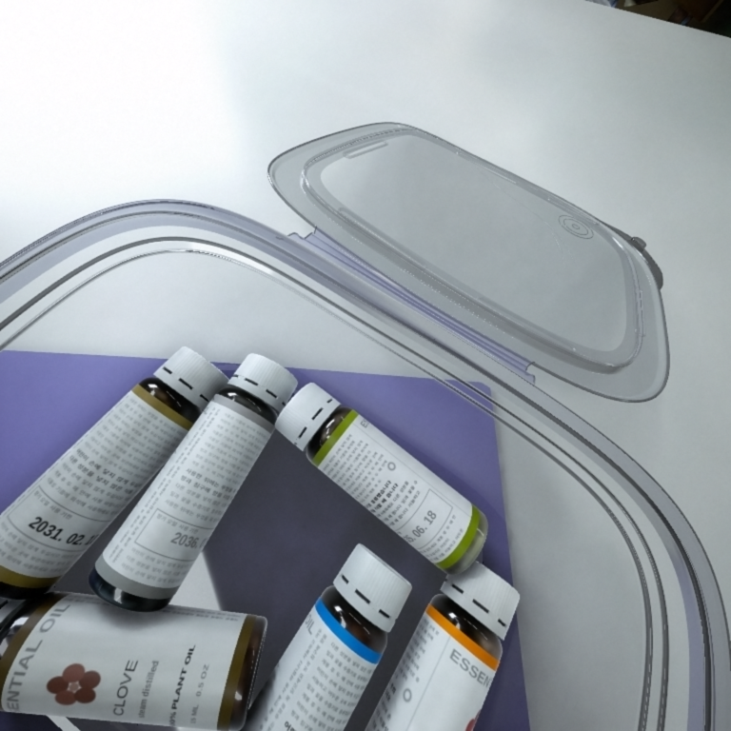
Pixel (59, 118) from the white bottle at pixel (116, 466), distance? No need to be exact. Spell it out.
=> nineteen centimetres
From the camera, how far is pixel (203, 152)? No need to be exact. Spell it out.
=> seventeen centimetres
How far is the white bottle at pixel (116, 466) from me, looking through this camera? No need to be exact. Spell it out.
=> ten centimetres
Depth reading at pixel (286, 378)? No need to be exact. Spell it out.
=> twelve centimetres
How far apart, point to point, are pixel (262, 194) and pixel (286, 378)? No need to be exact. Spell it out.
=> eleven centimetres
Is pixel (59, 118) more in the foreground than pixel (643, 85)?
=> yep
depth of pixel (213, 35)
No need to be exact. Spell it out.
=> twenty-one centimetres
